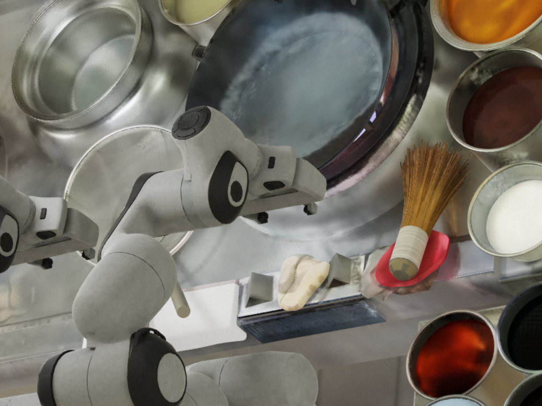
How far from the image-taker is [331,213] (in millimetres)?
3436

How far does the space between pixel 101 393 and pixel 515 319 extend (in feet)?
2.464

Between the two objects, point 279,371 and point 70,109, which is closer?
point 279,371

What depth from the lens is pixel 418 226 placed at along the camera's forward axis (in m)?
3.242

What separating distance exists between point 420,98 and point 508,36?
220 mm

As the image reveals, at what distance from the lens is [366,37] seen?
3.478m

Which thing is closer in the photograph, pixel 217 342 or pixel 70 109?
pixel 217 342

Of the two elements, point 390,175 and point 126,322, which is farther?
point 390,175

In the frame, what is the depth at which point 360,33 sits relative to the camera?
3494mm

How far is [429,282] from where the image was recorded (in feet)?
10.502

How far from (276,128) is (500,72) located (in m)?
0.450

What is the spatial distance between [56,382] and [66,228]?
23.48 inches

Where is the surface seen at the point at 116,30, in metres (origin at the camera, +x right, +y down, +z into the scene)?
(-0.315, -0.353, 3.985)

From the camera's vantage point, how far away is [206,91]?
11.785 feet

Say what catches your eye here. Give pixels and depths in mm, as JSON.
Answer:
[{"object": "bamboo wok brush", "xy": [429, 170], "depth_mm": 3309}, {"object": "cream folded cloth", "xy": [294, 293], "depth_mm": 3341}, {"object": "empty steel pot", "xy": [58, 48], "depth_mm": 4001}]

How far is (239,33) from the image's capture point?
142.07 inches

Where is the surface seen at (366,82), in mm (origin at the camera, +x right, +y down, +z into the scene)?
(168, -212, 3427)

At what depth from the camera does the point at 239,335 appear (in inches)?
134.85
